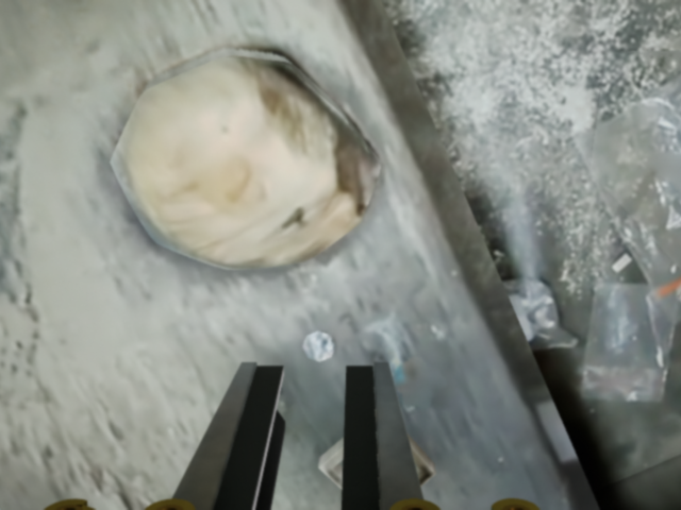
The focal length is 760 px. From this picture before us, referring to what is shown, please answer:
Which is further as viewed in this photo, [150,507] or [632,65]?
[632,65]

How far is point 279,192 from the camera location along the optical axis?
0.190 meters

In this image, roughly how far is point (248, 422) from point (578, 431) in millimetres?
232

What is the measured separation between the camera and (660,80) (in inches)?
12.31

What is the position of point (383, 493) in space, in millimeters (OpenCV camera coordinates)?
(9, 48, 152)

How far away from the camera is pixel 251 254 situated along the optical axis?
20.7 centimetres

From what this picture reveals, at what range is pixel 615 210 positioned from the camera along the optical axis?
13.04 inches

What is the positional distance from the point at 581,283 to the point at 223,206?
20.4cm

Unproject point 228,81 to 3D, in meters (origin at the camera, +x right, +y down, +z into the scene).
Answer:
(-0.029, -0.045, 0.195)

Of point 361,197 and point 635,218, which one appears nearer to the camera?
point 361,197

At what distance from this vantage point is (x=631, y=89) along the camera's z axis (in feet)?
1.031

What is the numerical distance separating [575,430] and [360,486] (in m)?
0.237

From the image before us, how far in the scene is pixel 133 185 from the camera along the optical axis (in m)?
0.204

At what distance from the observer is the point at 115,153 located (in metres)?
0.206

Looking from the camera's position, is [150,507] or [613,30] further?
[613,30]

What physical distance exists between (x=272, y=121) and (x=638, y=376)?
24.4 cm

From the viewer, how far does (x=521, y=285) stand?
0.343 metres
